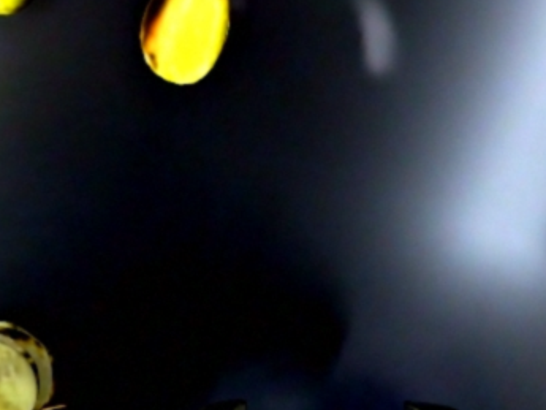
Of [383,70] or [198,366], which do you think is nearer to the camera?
[383,70]

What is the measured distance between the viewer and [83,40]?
0.679ft

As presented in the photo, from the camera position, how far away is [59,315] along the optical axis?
8.91 inches

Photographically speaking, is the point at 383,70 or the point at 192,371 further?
the point at 192,371

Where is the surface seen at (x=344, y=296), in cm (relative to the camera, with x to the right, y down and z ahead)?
(2.2, 2.9, 22.4)

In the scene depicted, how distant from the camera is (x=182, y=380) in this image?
231 mm

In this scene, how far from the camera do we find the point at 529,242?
0.721 ft

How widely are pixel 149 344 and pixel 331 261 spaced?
6.3 cm

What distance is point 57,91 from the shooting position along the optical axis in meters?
0.210

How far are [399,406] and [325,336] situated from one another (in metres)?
0.035

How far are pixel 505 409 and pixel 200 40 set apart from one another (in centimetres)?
15.1

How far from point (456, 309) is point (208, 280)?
7.8 cm

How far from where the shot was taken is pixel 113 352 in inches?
9.02

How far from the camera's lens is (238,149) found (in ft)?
0.701

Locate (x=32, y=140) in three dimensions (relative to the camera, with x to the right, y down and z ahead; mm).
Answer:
(-69, -18, 214)

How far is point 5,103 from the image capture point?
0.211 meters

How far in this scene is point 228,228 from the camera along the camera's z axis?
219 millimetres

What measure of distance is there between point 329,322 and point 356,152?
0.177 ft

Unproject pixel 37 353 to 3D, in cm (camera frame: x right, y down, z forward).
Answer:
(-7.2, 4.5, 22.1)

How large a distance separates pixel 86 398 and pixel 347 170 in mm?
111
